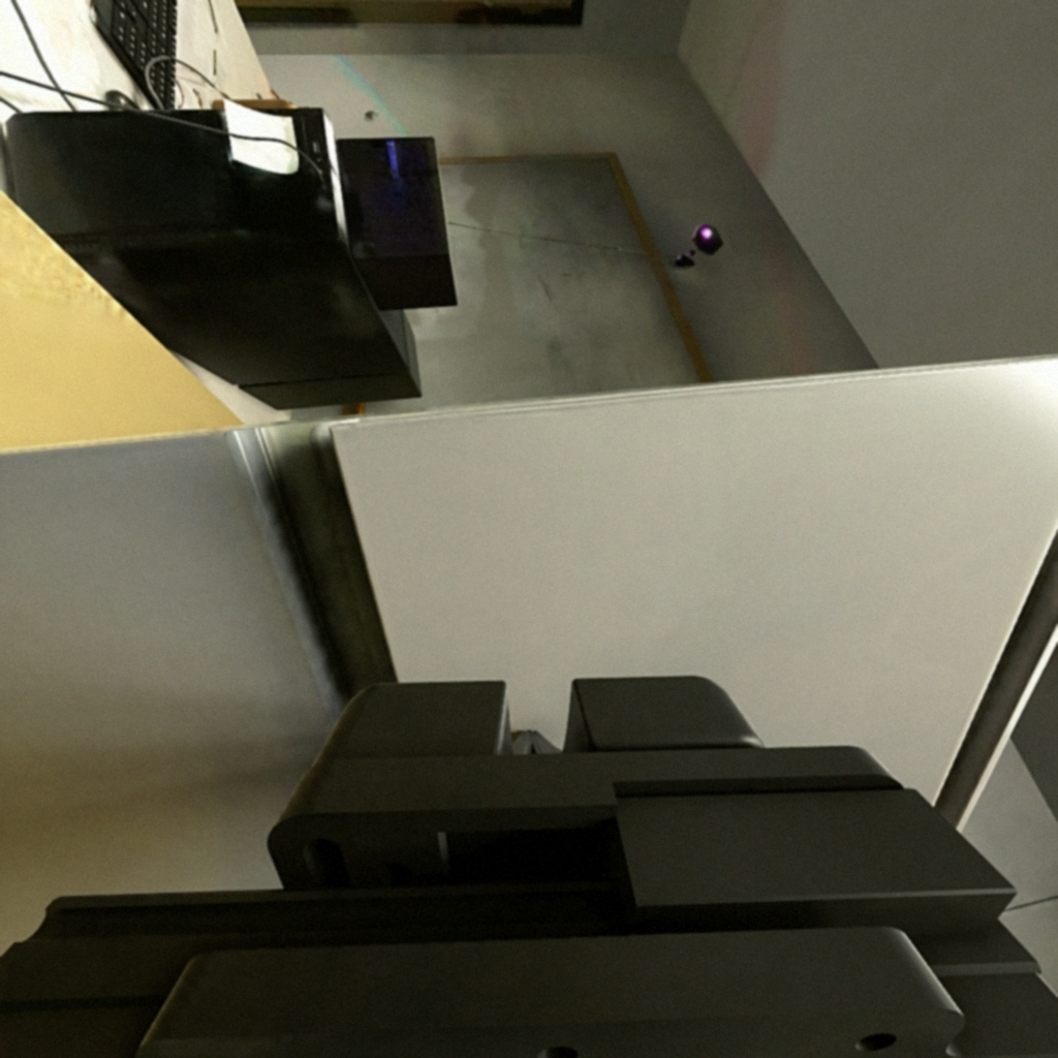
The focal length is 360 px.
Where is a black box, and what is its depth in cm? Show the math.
Position in the image: (405, 259)
Edges: (348, 228), (446, 215)
Size in pixels = √((446 - 348)² + (228 - 215)²) = 99 px
True size ≈ 14.6 cm
Depth = focal length · true size / size in pixels = 360 · 14.6 / 99 = 53.1 cm
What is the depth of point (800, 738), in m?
0.167
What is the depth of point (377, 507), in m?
0.105
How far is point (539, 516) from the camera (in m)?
0.113
